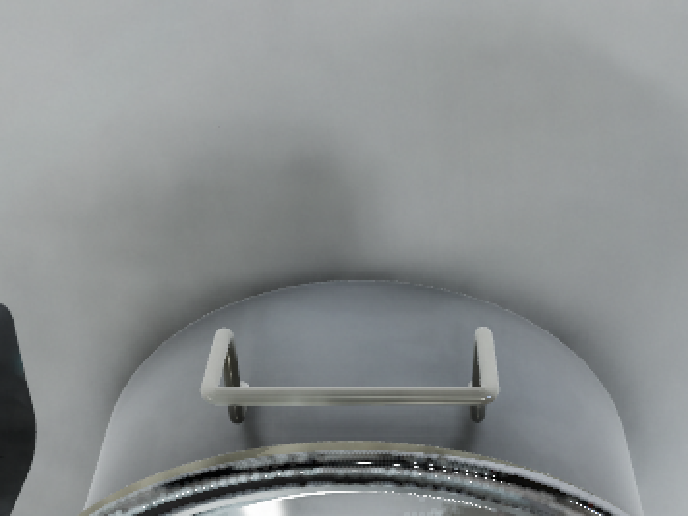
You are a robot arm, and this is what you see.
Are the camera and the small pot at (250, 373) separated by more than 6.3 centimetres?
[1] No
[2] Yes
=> [2] Yes
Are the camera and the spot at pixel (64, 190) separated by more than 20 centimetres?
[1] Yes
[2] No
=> [2] No
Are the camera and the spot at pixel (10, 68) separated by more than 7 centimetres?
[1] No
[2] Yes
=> [2] Yes
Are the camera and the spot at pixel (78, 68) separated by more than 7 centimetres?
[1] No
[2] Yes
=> [2] Yes
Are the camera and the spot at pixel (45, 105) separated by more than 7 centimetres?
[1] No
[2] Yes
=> [2] Yes
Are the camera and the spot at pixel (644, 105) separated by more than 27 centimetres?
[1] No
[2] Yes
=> [1] No
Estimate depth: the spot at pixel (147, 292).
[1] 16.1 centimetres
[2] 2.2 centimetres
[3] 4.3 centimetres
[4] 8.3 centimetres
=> [1] 16.1 centimetres
